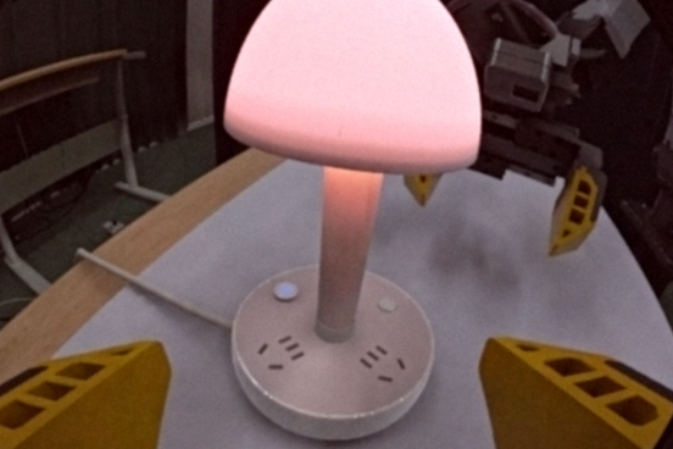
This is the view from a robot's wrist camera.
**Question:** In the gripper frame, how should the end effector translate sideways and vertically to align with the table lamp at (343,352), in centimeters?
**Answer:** 1.0 to the right / 5.9 down

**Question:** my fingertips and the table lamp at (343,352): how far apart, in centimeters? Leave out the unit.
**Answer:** 8.7

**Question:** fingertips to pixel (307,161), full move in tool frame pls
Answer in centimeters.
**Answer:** 0.3 to the left / 5.0 up / 1.8 forward

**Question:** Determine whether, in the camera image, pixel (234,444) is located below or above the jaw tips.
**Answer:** below

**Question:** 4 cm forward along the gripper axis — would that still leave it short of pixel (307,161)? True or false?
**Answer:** false

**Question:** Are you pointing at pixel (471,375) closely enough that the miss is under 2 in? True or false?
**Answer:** false

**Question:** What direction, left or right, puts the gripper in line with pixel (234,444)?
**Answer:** left

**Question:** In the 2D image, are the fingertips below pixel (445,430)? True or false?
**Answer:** false

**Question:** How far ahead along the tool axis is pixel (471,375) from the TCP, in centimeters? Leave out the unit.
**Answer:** 7.2

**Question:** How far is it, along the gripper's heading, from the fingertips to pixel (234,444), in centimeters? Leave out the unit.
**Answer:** 2.4

